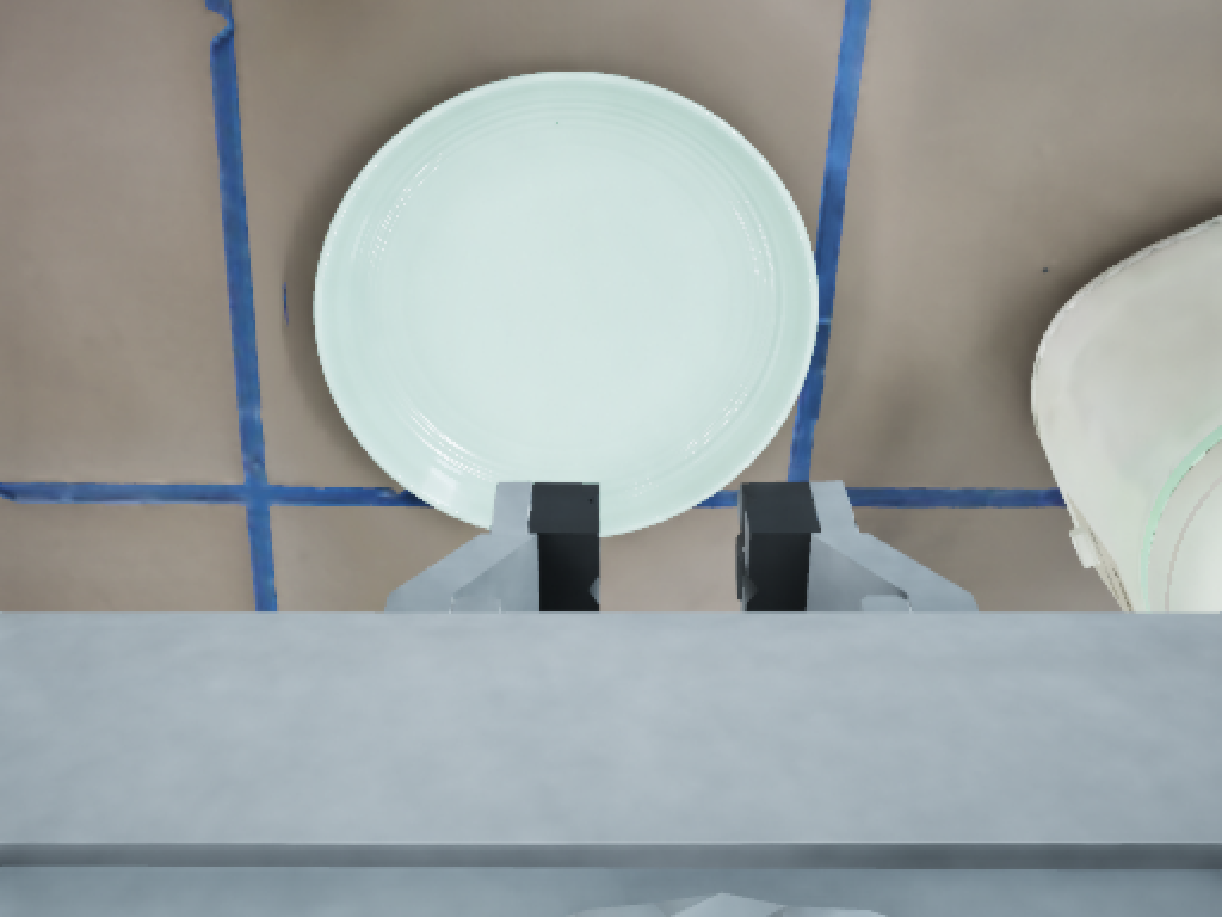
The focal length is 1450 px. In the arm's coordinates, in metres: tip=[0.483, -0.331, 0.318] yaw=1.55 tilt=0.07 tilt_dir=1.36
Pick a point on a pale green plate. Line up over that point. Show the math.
Pale green plate: at (566, 247)
Where the gripper would land: (569, 5)
Gap right in the image ~ -0.002 m
Gap up in the image ~ -0.092 m
Image right, in the arm's axes = (cos(yaw), sin(yaw)) = (cos(1.55), sin(1.55)) = (0.021, 1.000)
Image up, in the arm's axes = (-sin(yaw), cos(yaw)) = (-1.000, 0.021)
Move = gap right * image right + gap up * image up = -0.002 * (0.021, 1.000) + (-0.092) * (-1.000, 0.021) = (0.092, -0.004) m
Goal = tip + move = (0.483, -0.331) + (0.092, -0.004) = (0.575, -0.335) m
Distance to move = sqrt(0.092**2 + (-0.004)**2) = 0.092 m
Lined up before moving (within 0.02 m)? 0.092 >= 0.02, so no
